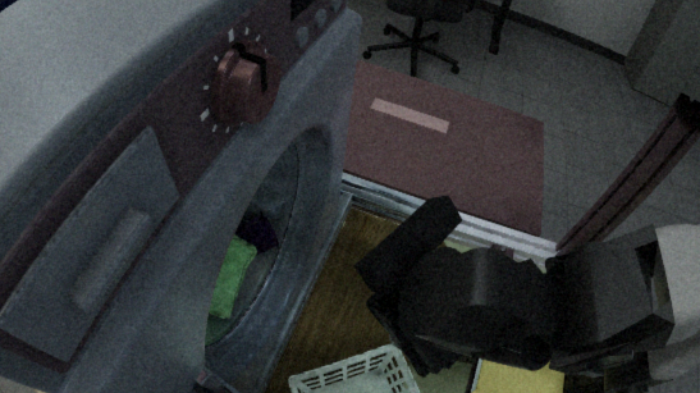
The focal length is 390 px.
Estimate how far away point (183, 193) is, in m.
0.185
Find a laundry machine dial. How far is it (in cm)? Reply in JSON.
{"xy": [252, 71], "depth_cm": 18.3}
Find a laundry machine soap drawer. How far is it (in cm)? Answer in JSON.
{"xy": [73, 269], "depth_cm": 10.9}
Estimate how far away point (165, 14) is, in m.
0.147
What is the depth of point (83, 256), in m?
0.114
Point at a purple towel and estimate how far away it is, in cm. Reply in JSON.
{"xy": [264, 231], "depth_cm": 43.4}
